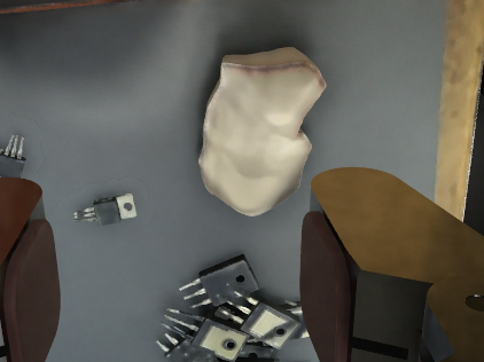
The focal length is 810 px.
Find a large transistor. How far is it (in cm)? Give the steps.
Position in the image: (217, 343)
Endpoints: (162, 315), (242, 346)
Apparent size = √((242 − 162)² + (346 − 315)²) = 86 px
Actual size ≈ 3.6 cm
Depth = focal length × actual size ÷ apparent size = 810 × 3.6 ÷ 86 = 33.9 cm
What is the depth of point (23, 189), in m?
0.185
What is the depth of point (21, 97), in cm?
30.5
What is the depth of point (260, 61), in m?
0.276
